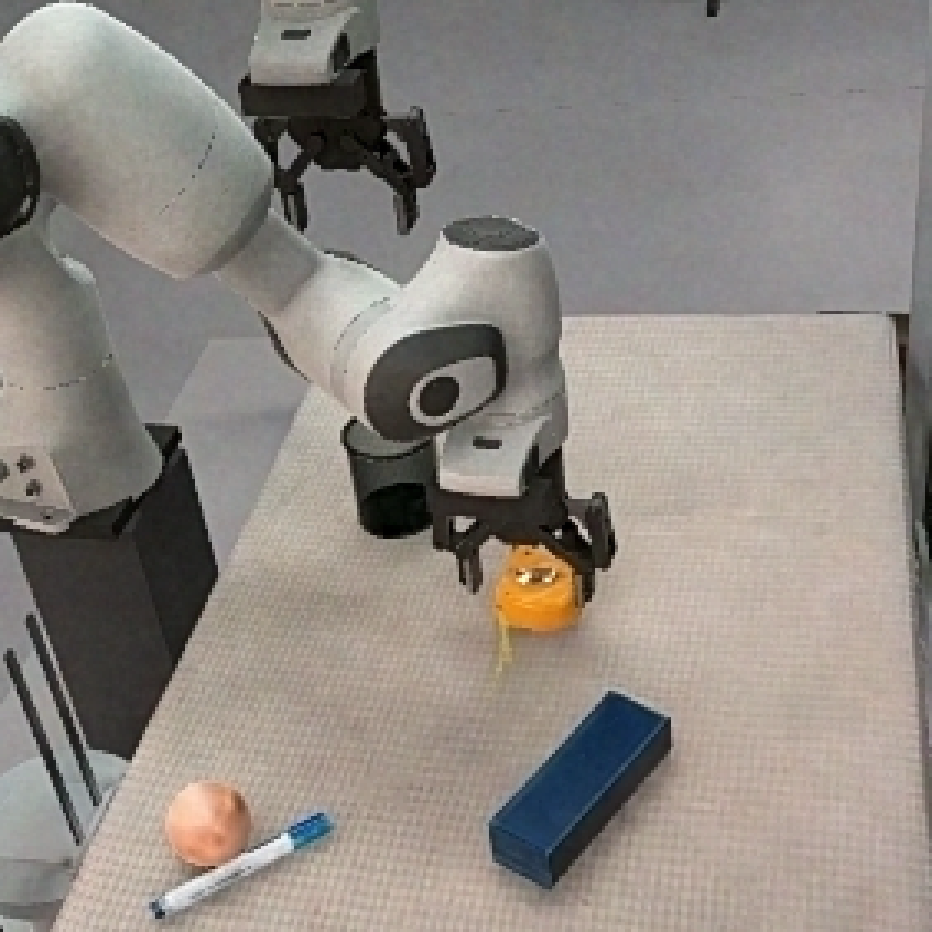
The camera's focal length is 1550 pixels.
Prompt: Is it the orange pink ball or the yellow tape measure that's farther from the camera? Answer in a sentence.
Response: Of the orange pink ball and the yellow tape measure, the one sitting further away is the yellow tape measure.

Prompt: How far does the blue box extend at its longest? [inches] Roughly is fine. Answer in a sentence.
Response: In real life, the blue box is about 6 inches long.

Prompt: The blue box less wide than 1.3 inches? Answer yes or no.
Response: No.

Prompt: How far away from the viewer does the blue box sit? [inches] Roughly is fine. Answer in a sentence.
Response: The distance between the lens and the blue box is 44 inches.

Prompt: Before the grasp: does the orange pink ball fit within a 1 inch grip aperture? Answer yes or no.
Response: No.

